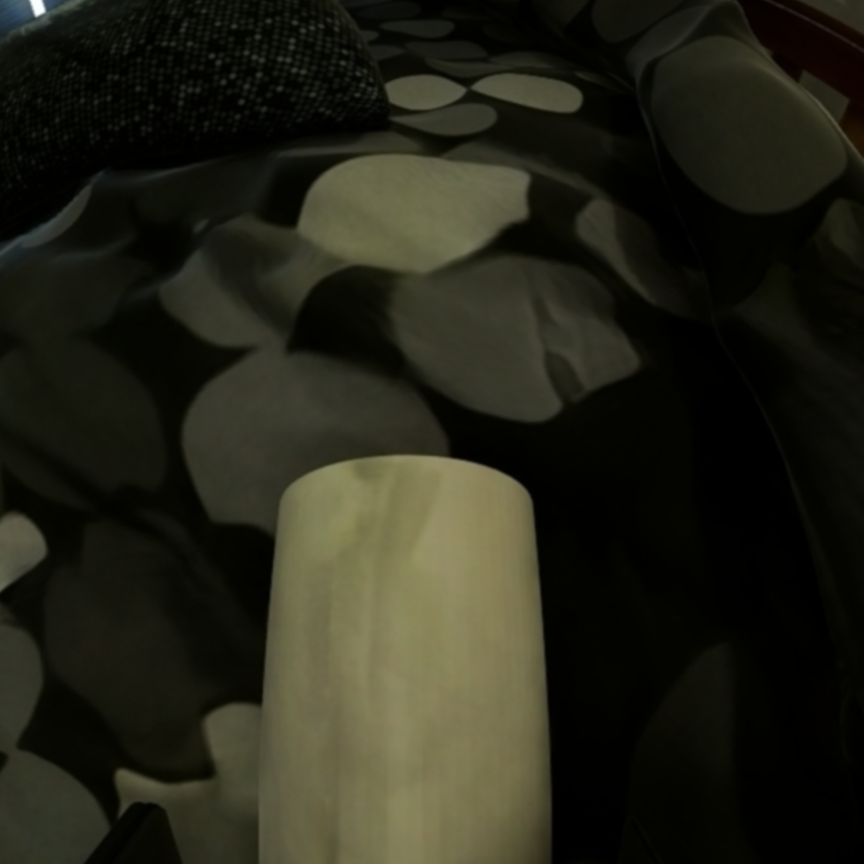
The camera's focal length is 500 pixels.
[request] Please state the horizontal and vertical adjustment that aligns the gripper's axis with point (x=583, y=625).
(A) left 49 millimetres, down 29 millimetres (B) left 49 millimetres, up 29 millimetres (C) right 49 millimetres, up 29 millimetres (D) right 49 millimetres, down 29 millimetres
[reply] C
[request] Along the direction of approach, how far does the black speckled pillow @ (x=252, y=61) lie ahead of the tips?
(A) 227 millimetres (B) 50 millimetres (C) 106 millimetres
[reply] C
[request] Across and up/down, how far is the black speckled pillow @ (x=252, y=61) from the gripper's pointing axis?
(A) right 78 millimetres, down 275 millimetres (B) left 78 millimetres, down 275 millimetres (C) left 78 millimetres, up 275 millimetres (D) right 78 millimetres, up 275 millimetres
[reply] C
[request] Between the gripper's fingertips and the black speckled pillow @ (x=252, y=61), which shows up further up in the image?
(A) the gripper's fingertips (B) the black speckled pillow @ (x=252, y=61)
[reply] B
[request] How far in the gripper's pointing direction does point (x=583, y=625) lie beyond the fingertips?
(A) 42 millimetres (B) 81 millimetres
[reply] A
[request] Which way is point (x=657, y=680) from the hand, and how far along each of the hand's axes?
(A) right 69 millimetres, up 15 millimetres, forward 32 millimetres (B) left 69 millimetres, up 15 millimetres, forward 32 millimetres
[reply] A
